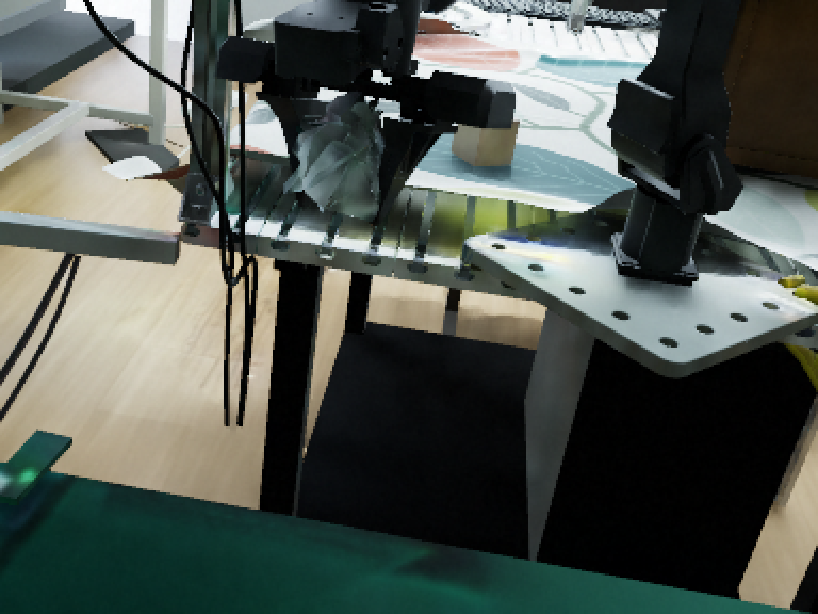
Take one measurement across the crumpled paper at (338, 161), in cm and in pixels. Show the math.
Physical size ≈ 7.6 cm
Edge pixels: (328, 210), (354, 91)
Apparent size = sqrt((354 - 328)^2 + (210 - 91)^2) = 122 px
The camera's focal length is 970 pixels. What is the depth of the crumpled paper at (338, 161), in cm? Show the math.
Distance from the camera = focal length * physical size / apparent size = 970 * 7.6 / 122 = 60.4 cm
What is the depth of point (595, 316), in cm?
72.5
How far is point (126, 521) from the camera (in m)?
0.537
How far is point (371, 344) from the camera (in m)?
1.911
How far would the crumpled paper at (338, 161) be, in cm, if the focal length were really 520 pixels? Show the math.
Distance from the camera = focal length * physical size / apparent size = 520 * 7.6 / 122 = 32.4 cm
